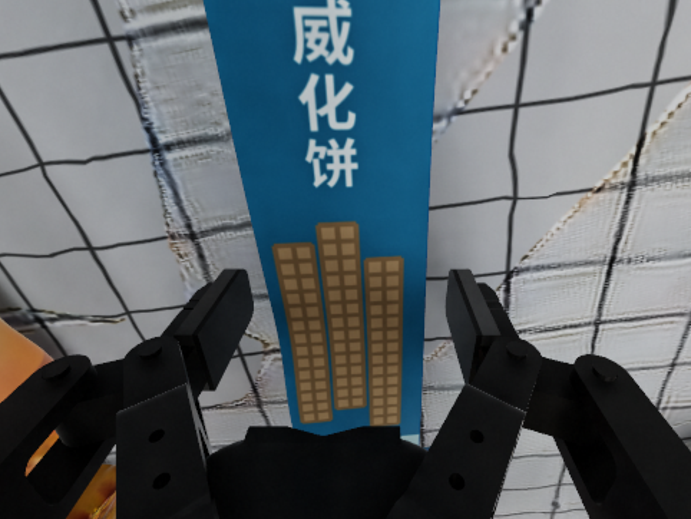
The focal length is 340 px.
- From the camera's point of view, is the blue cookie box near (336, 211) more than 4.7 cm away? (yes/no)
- yes
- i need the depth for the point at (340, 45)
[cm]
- Its depth is about 7.5 cm.
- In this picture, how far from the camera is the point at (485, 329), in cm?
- About 9.2 cm.
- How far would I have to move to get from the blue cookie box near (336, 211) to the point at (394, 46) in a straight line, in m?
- About 0.043 m.
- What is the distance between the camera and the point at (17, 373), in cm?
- Roughly 17.4 cm from the viewpoint.
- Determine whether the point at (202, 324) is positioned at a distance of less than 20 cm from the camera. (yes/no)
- yes
